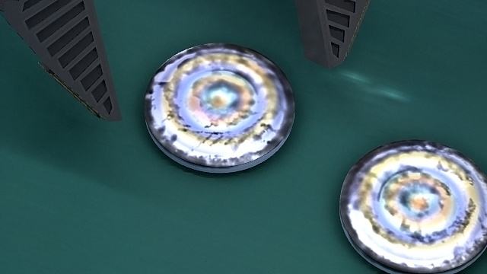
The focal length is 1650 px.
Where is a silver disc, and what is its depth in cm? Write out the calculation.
Pixel: (192, 100)
Opposite edges: (144, 108), (295, 108)
Size in the image = 295 − 144 = 151 px
Physical size ≈ 4.7 cm
Depth = focal length × physical size ÷ size in the image = 1650 × 4.7 ÷ 151 = 51.4 cm
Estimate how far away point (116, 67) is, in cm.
53.2
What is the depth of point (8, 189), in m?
0.506
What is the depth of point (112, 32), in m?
0.540
